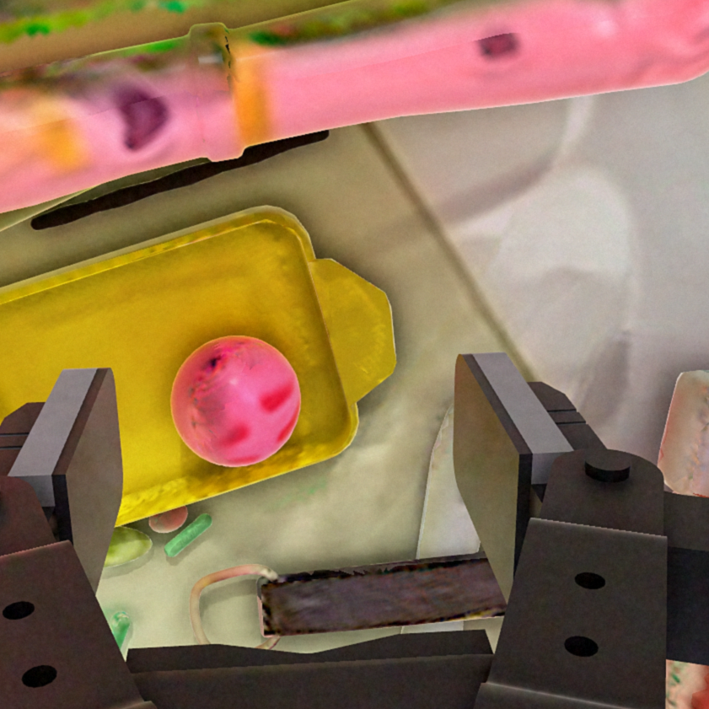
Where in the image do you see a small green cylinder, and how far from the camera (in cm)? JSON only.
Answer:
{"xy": [169, 548], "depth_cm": 29.9}

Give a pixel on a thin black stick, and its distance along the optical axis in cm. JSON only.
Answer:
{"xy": [248, 158], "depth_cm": 26.0}

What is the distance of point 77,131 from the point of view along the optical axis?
0.637 ft

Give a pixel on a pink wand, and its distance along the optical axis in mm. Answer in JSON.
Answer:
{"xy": [529, 26], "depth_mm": 198}

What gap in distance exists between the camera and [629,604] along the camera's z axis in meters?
0.08

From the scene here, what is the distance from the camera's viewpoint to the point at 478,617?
0.32m

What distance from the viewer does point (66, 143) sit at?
195 millimetres

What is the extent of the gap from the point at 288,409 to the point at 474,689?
0.18 metres

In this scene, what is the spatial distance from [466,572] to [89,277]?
141mm

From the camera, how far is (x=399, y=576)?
30.7cm

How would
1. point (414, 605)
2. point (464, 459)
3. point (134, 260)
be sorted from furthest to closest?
point (414, 605)
point (134, 260)
point (464, 459)

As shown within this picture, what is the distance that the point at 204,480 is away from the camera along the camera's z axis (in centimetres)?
29.2

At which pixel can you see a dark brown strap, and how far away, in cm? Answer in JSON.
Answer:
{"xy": [459, 593], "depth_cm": 31.2}

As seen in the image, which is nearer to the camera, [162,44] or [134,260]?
[162,44]

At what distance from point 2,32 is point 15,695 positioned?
17.3 centimetres

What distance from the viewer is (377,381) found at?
27.7 centimetres

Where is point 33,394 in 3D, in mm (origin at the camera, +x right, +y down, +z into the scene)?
(-89, 11, 279)

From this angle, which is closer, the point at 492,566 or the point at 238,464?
the point at 492,566

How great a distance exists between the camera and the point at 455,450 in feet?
0.52

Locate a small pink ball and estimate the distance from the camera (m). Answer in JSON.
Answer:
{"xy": [213, 408], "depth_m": 0.251}

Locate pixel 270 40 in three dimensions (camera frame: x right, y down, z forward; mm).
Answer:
(-16, -61, 198)

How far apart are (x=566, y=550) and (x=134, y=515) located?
21.4cm
